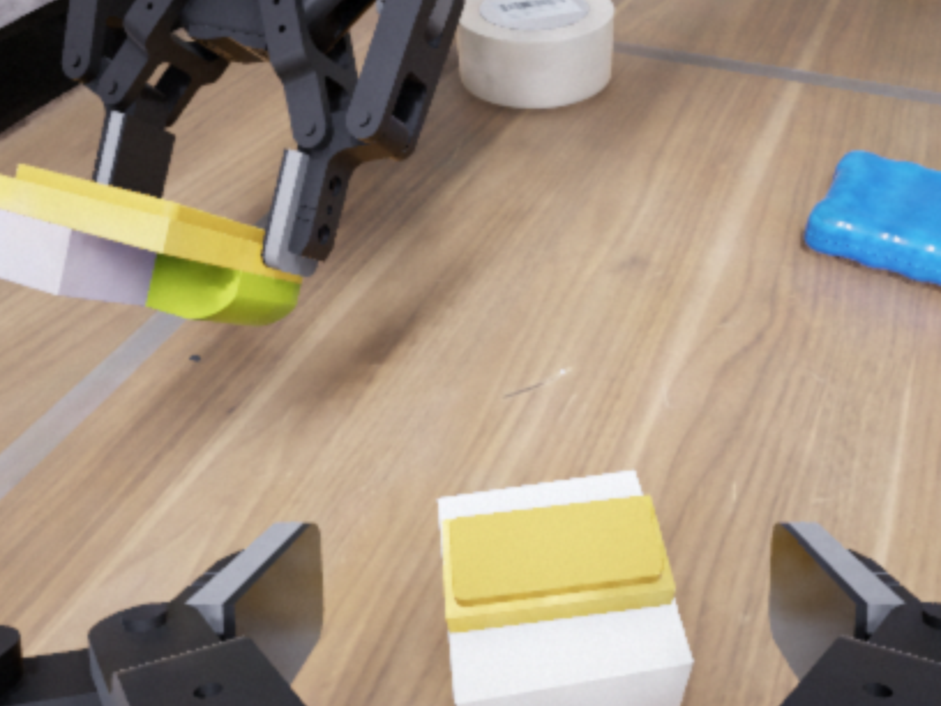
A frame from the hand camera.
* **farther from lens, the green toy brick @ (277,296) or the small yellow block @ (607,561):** green toy brick
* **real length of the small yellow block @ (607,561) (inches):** 2.5
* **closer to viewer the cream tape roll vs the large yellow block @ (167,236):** large yellow block
